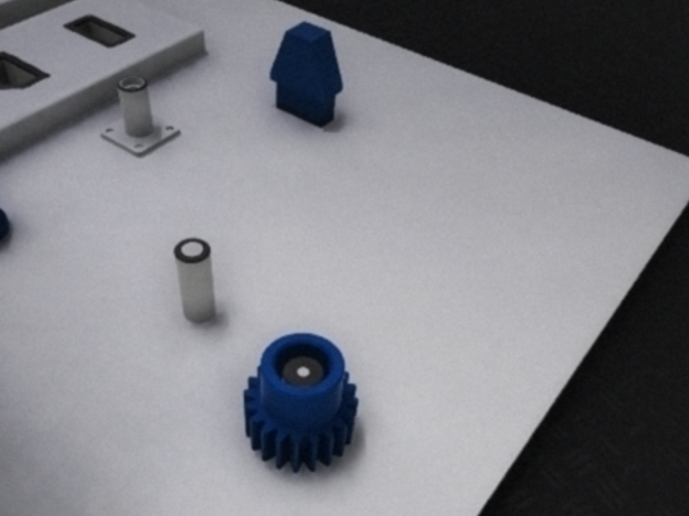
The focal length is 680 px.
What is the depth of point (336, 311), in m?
0.16
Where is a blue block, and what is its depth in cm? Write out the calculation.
Location: (298, 87)
Edge pixels: (295, 115), (324, 29)
Size in the image = √((324 − 295)² + (115 − 29)²) = 91 px
Physical size ≈ 2.7 cm
Depth = focal length × physical size ÷ size in the image = 680 × 2.7 ÷ 91 = 20.2 cm
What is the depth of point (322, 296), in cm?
16.2
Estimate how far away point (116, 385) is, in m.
0.14
